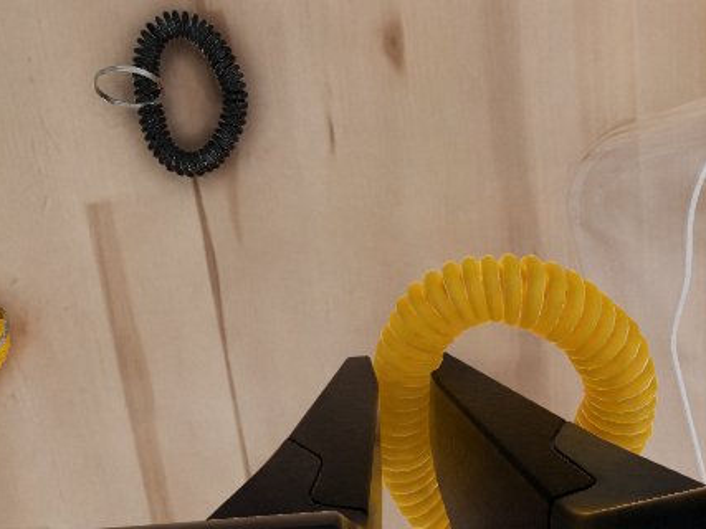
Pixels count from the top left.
What's the as-the-crow-flies distance from the spot at (x=147, y=48) to the spot at (x=210, y=43) in inches? Just the number. -> 0.9
What's the depth to the black spring keychain at (x=220, y=61) in inches? Just the number. -> 8.9
At what distance from the camera does the spot at (x=566, y=0) appear in inches? Just the number. -> 9.4
Depth reading at the spot at (x=523, y=452) in inches? Just the number. -> 2.6
How far back from the lens is the spot at (x=505, y=75) in inches? Just the number. -> 9.6
